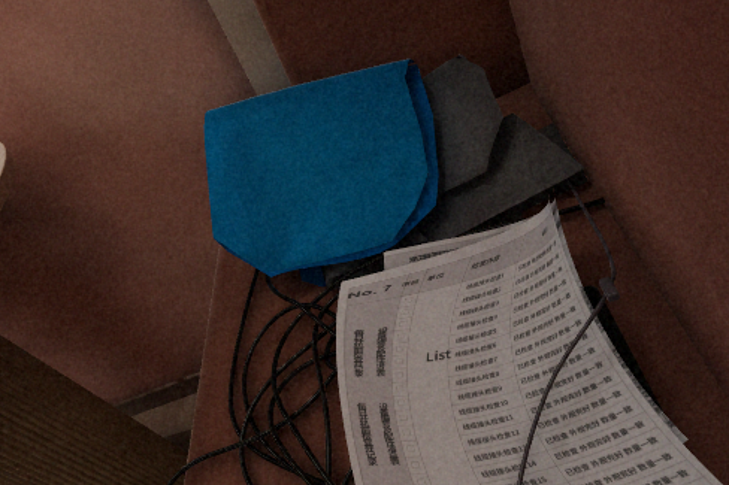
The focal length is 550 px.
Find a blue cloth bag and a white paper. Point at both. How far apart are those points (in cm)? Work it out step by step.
Blue cloth bag: at (293, 187), depth ≈ 70.9 cm
White paper: at (396, 258), depth ≈ 55.5 cm
Difference in the image plane ≈ 14.9 cm
Depth difference = 70.9 - 55.5 = 15.4 cm
Straight-line distance = sqrt(difference in the image plane^2 + depth difference^2) = sqrt(14.9^2 + 15.4^2) = 21.4 cm
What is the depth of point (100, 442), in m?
0.994
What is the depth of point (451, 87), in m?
0.658
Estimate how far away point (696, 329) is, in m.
0.428
